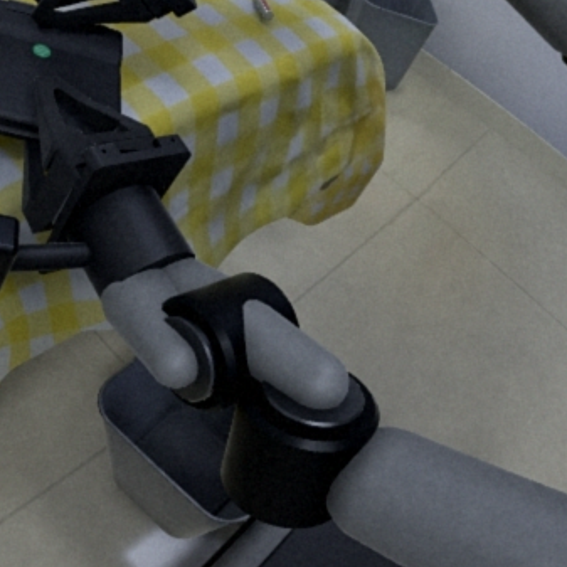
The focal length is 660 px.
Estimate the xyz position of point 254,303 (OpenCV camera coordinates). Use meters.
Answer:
(-0.013, 0.009, 0.302)

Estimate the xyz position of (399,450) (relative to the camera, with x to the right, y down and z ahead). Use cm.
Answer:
(5.0, 7.0, 27.3)

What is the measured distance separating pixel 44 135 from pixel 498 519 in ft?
0.96

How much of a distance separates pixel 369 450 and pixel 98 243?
169mm

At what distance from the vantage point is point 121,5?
375mm

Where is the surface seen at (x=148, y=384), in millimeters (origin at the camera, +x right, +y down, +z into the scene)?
(-175, 135, 857)

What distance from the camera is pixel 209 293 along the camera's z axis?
300 mm

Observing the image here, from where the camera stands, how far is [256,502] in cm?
28.5

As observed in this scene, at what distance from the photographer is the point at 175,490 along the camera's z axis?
0.71m

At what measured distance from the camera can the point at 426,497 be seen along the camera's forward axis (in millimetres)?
258

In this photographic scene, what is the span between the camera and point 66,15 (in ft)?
1.26

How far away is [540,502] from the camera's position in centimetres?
25.2

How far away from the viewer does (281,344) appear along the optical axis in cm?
28.4

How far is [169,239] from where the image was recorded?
0.34 meters

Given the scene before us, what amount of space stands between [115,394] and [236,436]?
0.53 metres
